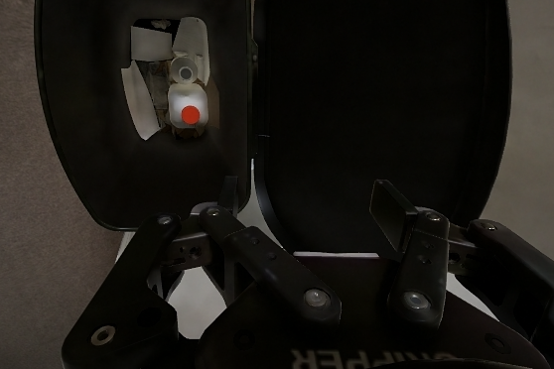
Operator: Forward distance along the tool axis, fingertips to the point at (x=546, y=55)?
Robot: approx. 22.1cm
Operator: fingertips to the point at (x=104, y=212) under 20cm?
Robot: no
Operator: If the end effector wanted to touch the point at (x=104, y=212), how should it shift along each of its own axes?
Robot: 26.5cm left, 15.4cm down and 22.5cm forward
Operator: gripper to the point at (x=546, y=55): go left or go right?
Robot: right
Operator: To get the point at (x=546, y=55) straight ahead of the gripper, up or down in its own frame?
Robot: up
